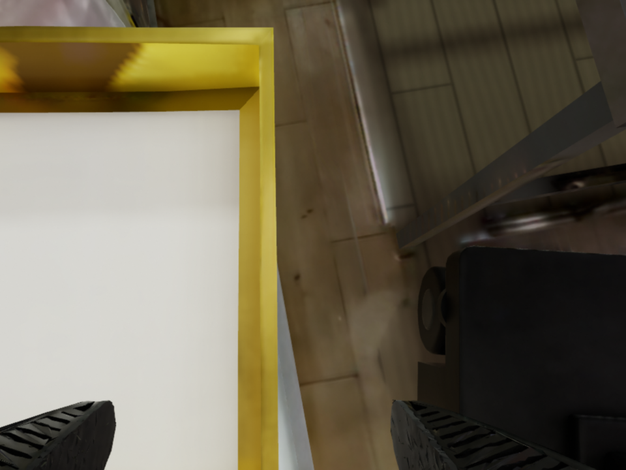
Operator: Taking depth into account, what's the distance between pixel (465, 450) and pixel (455, 283) (centimeters)? No need to be exact.
Robot: about 79 cm
Operator: Say the depth of pixel (465, 450). [centimeters] No need to be exact.
Robot: about 8 cm
Operator: Between pixel (8, 377) and pixel (93, 85), what's the distance (centimeters)? No need to be exact.
Robot: about 18 cm
Operator: Which object lies further away from the lens, pixel (455, 283) or pixel (160, 455)?
Robot: pixel (455, 283)
Operator: Work out how far pixel (305, 459) is from the camera's viewpoint. [centimeters] No need to be exact.
Robot: about 29 cm
Operator: What's the depth to pixel (93, 85) (centimeters)? No need to be exact.
Robot: about 30 cm
Operator: Camera-to-pixel (66, 117) range (centimeters)? No need to be exact.
Robot: about 31 cm
Operator: What is the depth value of pixel (8, 377) (centimeters)? No need to be exact.
Robot: about 28 cm
